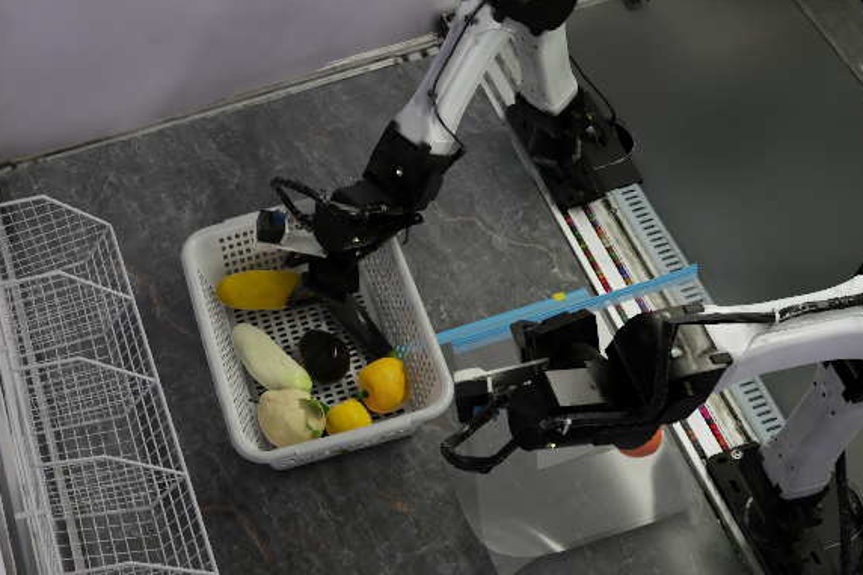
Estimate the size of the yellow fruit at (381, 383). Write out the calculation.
Actual size: about 6.5 cm
Edge pixels: (371, 362), (395, 410)
Apparent size = sqrt((395 - 371)^2 + (410 - 362)^2) = 54 px
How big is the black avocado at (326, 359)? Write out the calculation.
Actual size: about 7.7 cm
Edge pixels: (302, 335), (344, 377)
Apparent size = sqrt((344 - 302)^2 + (377 - 335)^2) = 59 px
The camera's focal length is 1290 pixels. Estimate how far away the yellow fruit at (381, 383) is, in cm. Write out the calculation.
Depth = focal length * actual size / apparent size = 1290 * 6.5 / 54 = 155.3 cm
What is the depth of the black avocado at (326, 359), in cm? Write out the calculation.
Depth = focal length * actual size / apparent size = 1290 * 7.7 / 59 = 168.4 cm
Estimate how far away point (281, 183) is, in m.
1.475
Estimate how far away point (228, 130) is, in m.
1.902
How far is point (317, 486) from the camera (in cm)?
156.3
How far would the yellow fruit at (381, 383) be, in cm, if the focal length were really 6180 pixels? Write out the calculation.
Depth = focal length * actual size / apparent size = 6180 * 6.5 / 54 = 743.9 cm
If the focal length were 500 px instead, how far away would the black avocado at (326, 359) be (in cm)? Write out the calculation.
Depth = focal length * actual size / apparent size = 500 * 7.7 / 59 = 65.3 cm
